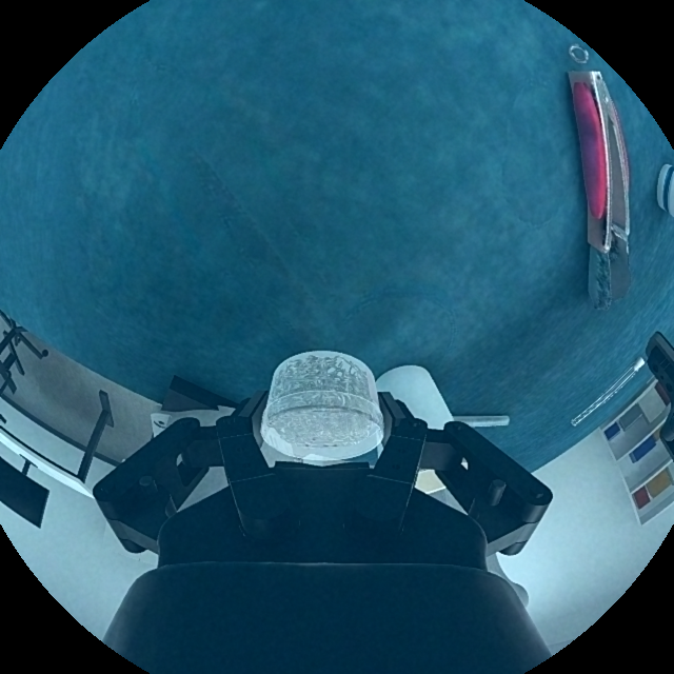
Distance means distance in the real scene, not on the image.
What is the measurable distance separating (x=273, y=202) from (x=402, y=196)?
70mm

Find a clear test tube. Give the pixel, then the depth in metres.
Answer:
[614, 389], 0.319 metres

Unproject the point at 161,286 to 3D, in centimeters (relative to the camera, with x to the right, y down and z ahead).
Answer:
(-11.9, -3.4, 15.1)

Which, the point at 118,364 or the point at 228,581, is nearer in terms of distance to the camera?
the point at 228,581

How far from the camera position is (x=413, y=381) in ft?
0.663

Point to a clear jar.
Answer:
(294, 378)

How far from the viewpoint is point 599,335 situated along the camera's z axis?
0.223m

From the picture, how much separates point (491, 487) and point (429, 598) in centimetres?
6.1

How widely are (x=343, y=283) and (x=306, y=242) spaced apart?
0.035m

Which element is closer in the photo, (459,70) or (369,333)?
(459,70)

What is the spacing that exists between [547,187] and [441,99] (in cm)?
9.4

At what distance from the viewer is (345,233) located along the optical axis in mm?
141

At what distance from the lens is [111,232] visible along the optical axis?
0.388ft

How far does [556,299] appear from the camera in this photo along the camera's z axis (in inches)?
7.14

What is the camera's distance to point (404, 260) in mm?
155

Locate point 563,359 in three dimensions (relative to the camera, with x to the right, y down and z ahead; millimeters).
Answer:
(281, 28, 243)

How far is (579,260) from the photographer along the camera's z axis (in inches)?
6.08

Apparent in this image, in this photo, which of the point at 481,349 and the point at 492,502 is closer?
the point at 492,502

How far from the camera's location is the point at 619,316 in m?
0.204
